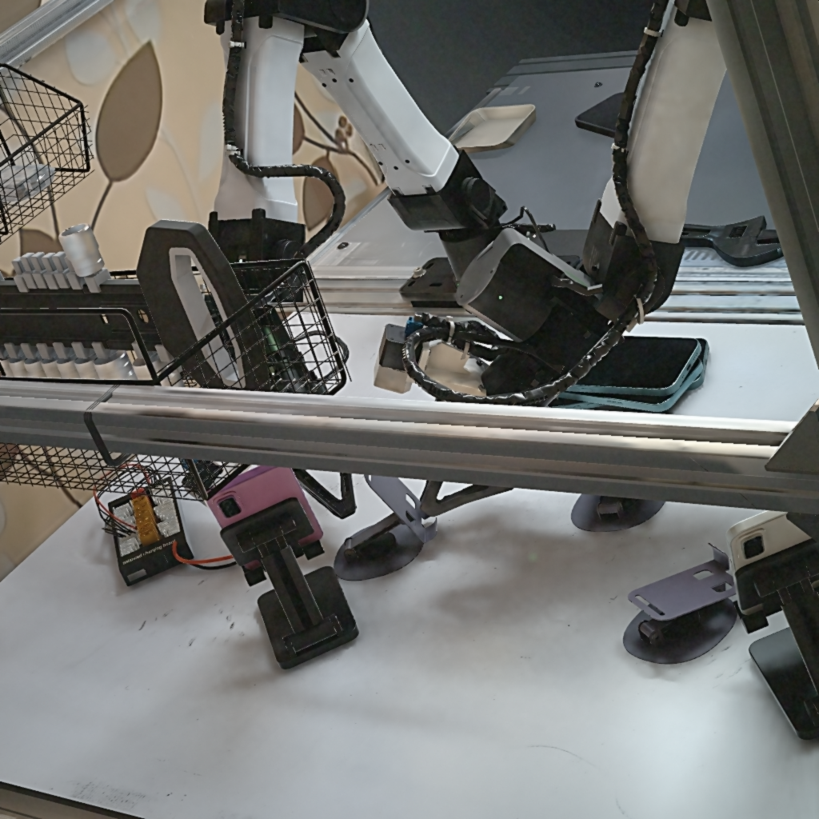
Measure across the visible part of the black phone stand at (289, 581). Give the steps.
Physical size ≈ 12.8 cm
Edge pixels: (258, 511), (322, 654)
Size in the image = √((322 − 258)² + (654 − 511)²) = 157 px
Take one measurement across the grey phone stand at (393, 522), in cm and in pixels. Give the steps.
Physical size ≈ 8.5 cm
Edge pixels: (374, 578), (406, 487)
Size in the image = √((406 − 374)² + (578 − 487)²) = 96 px
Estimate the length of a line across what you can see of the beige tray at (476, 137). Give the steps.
Physical size ≈ 10.1 cm
Edge pixels: (452, 133), (534, 122)
Size in the image = √((534 − 452)² + (133 − 122)²) = 83 px
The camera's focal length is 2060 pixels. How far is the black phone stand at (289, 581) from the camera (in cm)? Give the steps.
Depth = focal length × physical size ÷ size in the image = 2060 × 12.8 ÷ 157 = 167.9 cm
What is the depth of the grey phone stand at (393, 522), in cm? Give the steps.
Depth = focal length × physical size ÷ size in the image = 2060 × 8.5 ÷ 96 = 182.4 cm
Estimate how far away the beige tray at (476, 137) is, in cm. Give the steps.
Depth = focal length × physical size ÷ size in the image = 2060 × 10.1 ÷ 83 = 250.7 cm
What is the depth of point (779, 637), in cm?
146.6
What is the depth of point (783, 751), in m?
1.38
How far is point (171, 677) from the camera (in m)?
1.72
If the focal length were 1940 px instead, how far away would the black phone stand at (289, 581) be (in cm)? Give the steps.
Depth = focal length × physical size ÷ size in the image = 1940 × 12.8 ÷ 157 = 158.2 cm
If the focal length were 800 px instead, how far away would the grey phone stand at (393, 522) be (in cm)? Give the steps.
Depth = focal length × physical size ÷ size in the image = 800 × 8.5 ÷ 96 = 70.8 cm
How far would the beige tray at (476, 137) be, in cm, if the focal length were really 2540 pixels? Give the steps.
Depth = focal length × physical size ÷ size in the image = 2540 × 10.1 ÷ 83 = 309.1 cm
